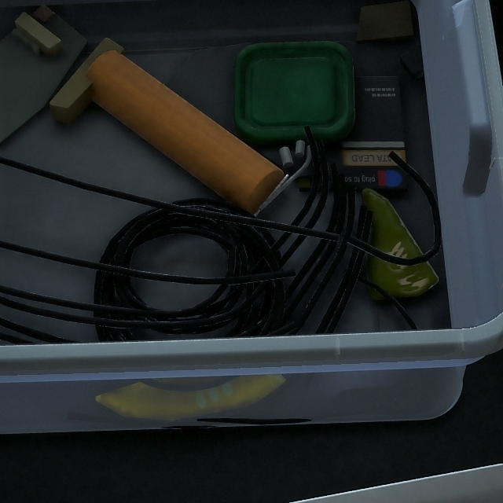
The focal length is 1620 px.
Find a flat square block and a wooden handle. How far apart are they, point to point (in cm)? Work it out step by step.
Flat square block: pixel (377, 24), depth ≈ 117.3 cm
Wooden handle: pixel (167, 109), depth ≈ 110.7 cm
Gap across the image ≈ 16.3 cm
Depth gap = 117.3 - 110.7 = 6.6 cm
Straight-line distance = sqrt(gap across the image^2 + depth gap^2) = sqrt(16.3^2 + 6.6^2) = 17.6 cm
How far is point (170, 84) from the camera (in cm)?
115.0
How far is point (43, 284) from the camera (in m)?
1.069
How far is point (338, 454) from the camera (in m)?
1.007
